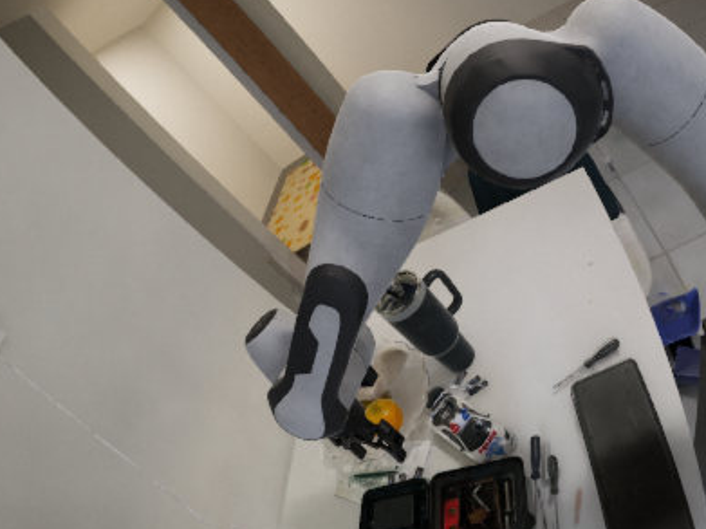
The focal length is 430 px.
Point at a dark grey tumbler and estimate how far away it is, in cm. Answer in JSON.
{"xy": [430, 331], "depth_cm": 77.6}
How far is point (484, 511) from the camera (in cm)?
55.0
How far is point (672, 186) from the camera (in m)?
1.66
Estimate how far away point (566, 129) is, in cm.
23.5
